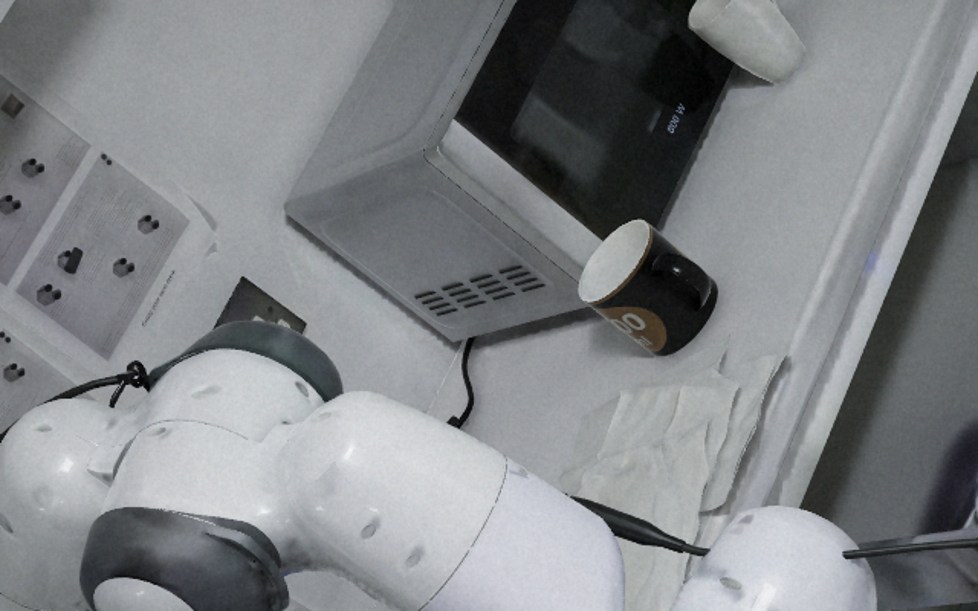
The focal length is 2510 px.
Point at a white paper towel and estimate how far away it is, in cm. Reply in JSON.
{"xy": [740, 417], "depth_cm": 207.9}
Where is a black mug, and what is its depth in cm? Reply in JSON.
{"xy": [619, 290], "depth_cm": 220.1}
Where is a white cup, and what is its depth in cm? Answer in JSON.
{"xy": [752, 32], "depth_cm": 236.3}
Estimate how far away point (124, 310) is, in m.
2.404
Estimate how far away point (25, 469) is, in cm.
148.0
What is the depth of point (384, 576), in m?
1.400
